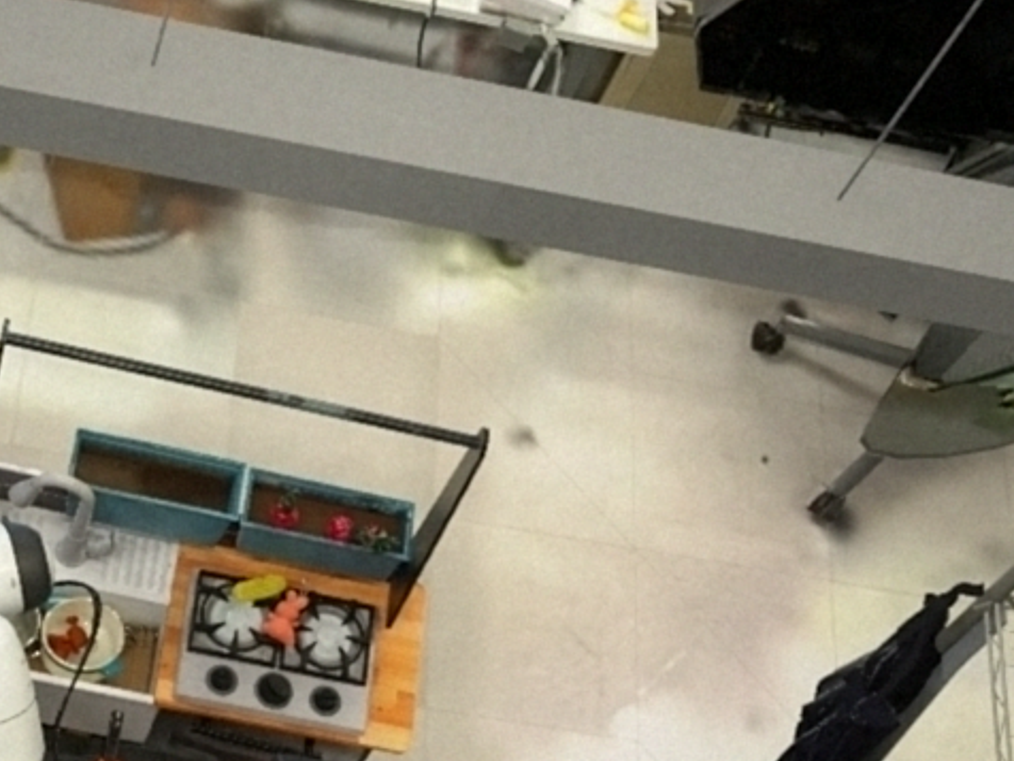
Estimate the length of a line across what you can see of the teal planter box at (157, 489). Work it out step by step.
Actual size ≈ 26.2 cm
Edges: (68, 470), (240, 507)
Apparent size = √((240 - 68)² + (507 - 470)²) = 176 px
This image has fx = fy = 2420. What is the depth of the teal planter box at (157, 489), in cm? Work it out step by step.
Depth = focal length · actual size / apparent size = 2420 · 26.2 / 176 = 360.2 cm
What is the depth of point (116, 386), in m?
4.533
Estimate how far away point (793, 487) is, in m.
4.774
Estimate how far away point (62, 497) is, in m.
3.678
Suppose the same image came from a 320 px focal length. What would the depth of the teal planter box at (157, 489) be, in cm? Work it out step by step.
Depth = focal length · actual size / apparent size = 320 · 26.2 / 176 = 47.6 cm
